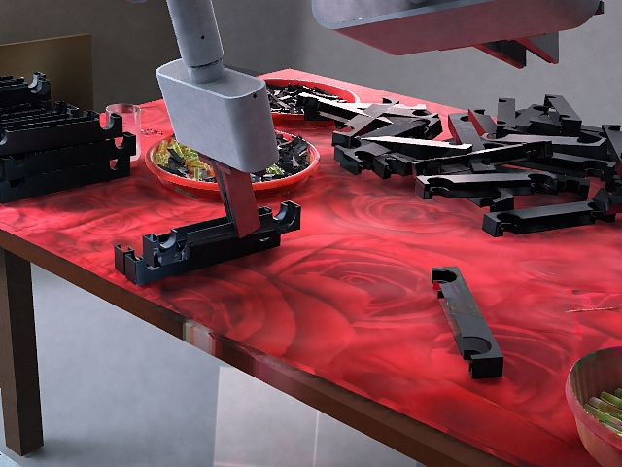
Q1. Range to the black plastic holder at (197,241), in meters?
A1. about 0.98 m

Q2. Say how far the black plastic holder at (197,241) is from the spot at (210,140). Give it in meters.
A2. about 0.12 m

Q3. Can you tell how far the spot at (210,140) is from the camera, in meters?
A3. about 0.94 m

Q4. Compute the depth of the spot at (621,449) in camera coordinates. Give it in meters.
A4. about 0.69 m

